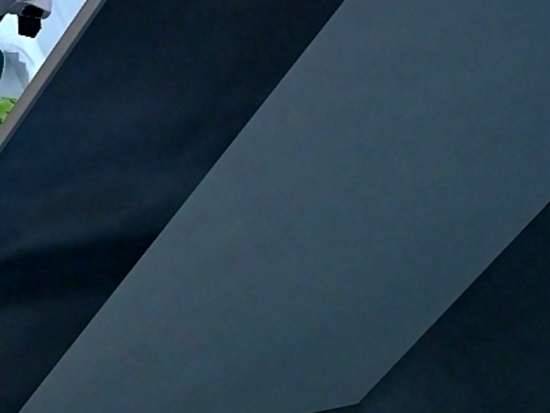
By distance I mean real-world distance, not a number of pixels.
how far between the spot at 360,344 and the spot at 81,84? 1.35 meters
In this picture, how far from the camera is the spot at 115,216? 4.21 meters
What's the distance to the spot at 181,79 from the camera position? 3.93 meters
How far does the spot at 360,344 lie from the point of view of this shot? 5.06 meters
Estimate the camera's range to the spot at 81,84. 3.82 meters
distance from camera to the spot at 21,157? 3.93 meters
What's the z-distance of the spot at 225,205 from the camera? 4.33 meters
